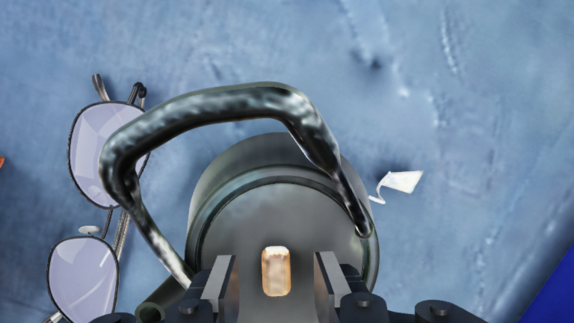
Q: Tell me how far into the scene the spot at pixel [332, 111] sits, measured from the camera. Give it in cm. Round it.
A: 22 centimetres
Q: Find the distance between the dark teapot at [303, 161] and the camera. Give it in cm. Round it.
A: 17 centimetres
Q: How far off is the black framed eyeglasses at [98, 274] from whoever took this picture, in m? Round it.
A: 0.21 metres
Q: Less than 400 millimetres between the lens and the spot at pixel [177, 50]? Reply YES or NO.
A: YES
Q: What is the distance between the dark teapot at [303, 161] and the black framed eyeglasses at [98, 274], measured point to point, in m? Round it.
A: 0.12 metres
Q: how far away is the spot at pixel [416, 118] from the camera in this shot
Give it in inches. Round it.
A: 9 inches
